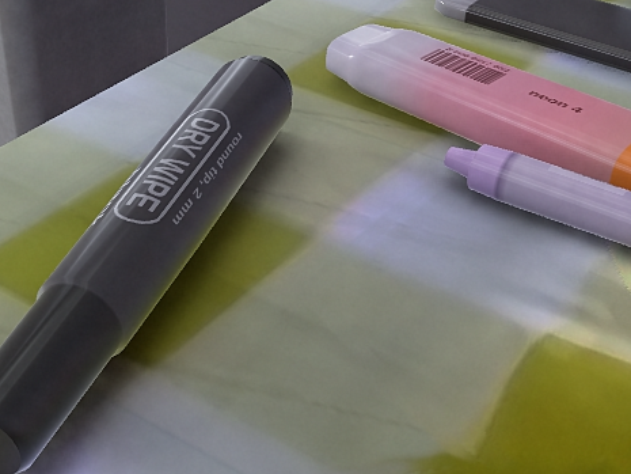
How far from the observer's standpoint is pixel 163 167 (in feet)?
0.702

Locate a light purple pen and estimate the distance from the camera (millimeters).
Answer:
[601,215], 229 millimeters

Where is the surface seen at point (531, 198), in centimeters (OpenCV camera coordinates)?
(4.7, -0.8, 23.6)

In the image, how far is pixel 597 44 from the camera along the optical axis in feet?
0.997

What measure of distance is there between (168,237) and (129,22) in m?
0.521

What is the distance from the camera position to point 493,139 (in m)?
0.258

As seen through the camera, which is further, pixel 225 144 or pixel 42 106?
pixel 42 106

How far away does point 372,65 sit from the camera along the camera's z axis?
27.5cm

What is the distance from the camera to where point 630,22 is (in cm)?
31.6

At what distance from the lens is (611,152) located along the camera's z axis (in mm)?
240

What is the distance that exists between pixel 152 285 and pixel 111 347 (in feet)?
0.051

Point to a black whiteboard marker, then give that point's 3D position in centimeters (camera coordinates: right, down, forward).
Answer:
(69,340), at (-4.1, 1.7, 17.6)

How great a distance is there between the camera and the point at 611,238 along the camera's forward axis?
231 millimetres

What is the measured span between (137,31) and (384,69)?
0.463 metres

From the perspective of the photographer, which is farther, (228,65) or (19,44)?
(19,44)

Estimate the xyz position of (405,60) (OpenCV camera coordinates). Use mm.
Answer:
(23, -45, 273)

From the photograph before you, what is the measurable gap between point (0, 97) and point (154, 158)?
46.8cm

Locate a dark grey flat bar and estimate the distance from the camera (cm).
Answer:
[527, 18], 31.6 cm

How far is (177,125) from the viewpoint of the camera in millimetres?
231

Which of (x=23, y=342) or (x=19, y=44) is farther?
(x=19, y=44)
